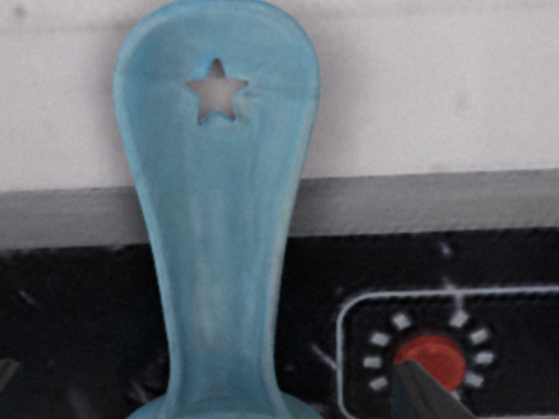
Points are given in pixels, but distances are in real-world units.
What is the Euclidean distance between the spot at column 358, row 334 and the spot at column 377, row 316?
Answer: 5 millimeters
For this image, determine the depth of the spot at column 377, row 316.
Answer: 151 millimeters
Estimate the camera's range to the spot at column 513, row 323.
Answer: 153 millimeters
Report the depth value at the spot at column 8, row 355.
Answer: 153 millimeters
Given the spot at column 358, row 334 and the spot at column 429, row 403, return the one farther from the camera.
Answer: the spot at column 358, row 334
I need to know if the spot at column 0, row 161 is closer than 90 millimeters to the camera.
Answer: no
